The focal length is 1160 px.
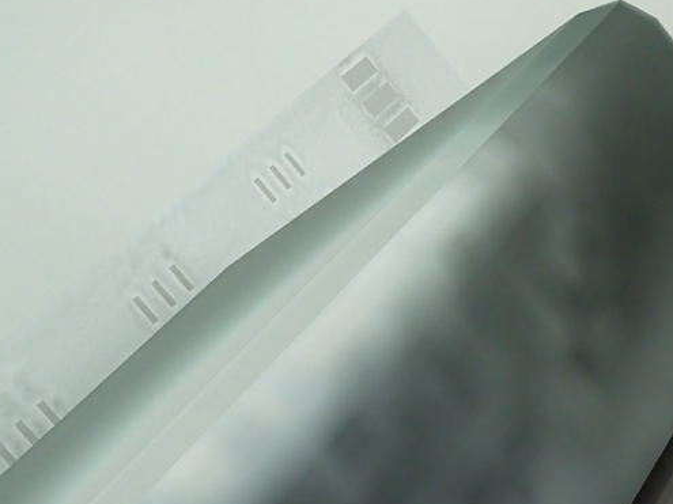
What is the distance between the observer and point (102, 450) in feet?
0.442

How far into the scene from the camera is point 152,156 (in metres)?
0.271

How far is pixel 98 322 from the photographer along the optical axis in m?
0.249

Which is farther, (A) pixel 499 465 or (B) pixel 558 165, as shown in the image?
(B) pixel 558 165

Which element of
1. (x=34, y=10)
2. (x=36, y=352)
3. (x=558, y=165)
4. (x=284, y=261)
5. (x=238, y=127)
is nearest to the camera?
(x=558, y=165)

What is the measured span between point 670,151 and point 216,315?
0.070 metres

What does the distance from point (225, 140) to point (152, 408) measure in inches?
6.16

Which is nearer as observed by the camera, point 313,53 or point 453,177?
point 453,177

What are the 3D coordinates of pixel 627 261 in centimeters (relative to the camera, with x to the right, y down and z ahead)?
(3.6, 0.1, 14.7)

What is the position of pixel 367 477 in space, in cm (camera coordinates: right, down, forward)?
(0.3, 2.2, 11.5)

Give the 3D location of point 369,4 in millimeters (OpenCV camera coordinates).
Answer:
(9, -69, 327)

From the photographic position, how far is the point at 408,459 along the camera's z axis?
11.8cm

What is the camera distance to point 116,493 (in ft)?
0.349

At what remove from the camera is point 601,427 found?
13.4 cm

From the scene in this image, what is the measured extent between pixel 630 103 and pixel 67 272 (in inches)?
5.34

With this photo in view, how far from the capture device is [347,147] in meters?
0.304

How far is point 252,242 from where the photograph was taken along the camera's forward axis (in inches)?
10.92

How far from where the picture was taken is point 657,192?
0.507 feet

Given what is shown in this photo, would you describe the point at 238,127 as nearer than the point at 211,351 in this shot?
No

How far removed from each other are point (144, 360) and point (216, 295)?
18 mm

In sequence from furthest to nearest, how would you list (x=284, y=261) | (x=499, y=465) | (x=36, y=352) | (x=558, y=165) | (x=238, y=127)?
(x=238, y=127), (x=36, y=352), (x=284, y=261), (x=558, y=165), (x=499, y=465)

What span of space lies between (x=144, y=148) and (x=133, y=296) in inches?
1.47
